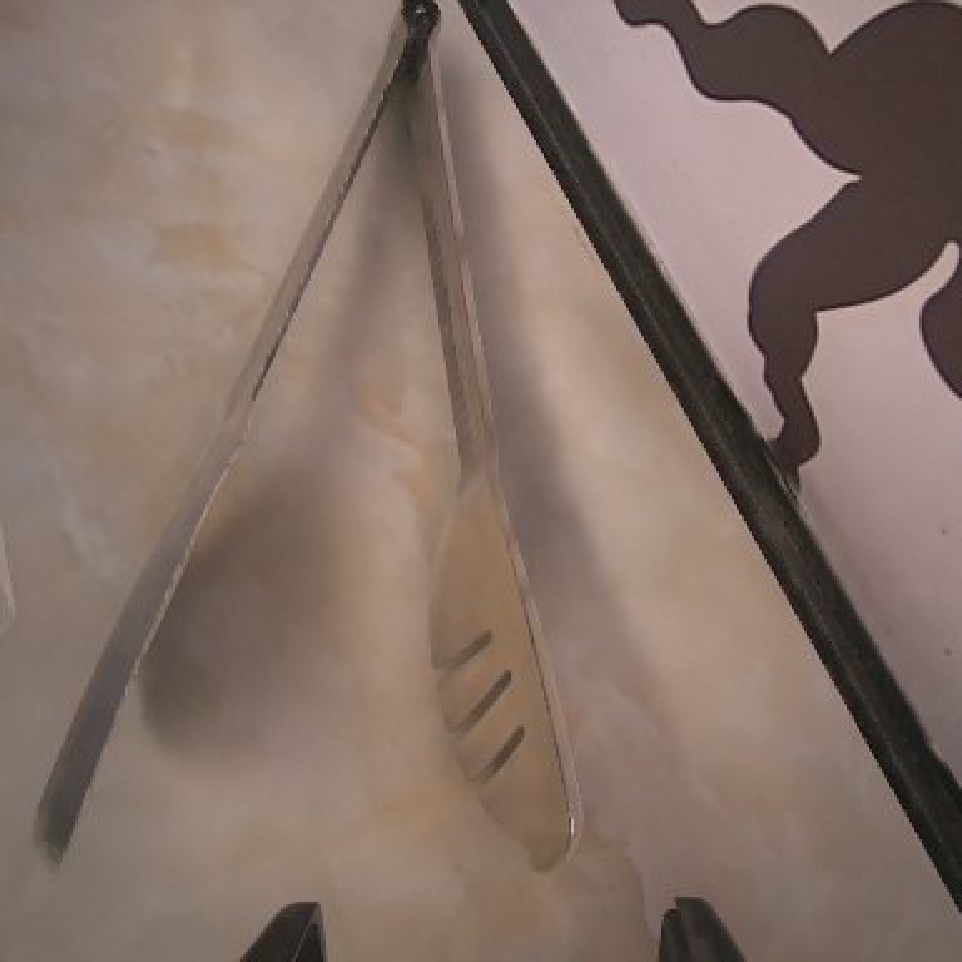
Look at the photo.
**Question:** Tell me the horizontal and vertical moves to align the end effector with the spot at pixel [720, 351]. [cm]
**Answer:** 7 centimeters to the right; 2 centimeters up

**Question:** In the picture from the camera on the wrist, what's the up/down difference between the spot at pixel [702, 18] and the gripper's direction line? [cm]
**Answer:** 12 centimeters up

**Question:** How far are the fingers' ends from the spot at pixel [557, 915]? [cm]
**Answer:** Approx. 10 centimeters

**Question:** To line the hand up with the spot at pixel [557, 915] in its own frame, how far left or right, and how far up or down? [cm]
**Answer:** 1 centimeter to the right; 8 centimeters down

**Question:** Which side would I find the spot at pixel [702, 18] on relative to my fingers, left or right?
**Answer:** Right

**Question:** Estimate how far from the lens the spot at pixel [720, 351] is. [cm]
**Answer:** Approx. 28 centimeters

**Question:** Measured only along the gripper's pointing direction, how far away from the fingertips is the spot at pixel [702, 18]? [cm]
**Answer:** Approx. 23 centimeters

